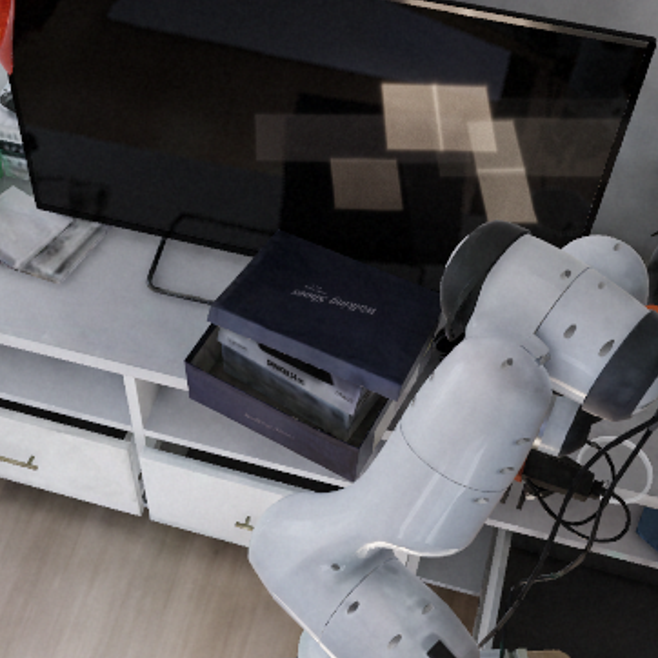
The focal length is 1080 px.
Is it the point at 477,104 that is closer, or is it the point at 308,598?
the point at 308,598

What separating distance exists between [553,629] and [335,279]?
0.823 meters

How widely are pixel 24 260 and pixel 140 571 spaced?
2.350ft

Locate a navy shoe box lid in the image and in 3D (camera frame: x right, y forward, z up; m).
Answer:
(388, 338), at (0.089, 1.645, -0.015)

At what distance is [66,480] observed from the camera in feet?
7.003

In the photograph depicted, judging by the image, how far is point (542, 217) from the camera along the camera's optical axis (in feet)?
5.455

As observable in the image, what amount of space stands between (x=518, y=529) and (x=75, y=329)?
83.5 cm

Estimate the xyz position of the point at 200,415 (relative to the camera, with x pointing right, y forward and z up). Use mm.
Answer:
(-235, 1978, -158)

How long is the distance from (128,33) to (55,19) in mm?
115

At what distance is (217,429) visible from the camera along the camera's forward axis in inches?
77.19

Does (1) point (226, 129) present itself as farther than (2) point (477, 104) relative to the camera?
Yes

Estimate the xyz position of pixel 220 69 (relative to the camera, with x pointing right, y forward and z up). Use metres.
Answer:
(-0.161, 1.591, 0.385)

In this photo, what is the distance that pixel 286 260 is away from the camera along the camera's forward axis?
5.744 ft

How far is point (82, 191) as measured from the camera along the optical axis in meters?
1.876

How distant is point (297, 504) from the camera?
40.84 inches

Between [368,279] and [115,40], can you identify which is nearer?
[115,40]

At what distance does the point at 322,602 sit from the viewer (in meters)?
0.993

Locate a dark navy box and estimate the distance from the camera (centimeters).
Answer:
(226, 397), 168.3 centimeters

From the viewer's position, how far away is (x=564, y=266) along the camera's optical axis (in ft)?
3.088
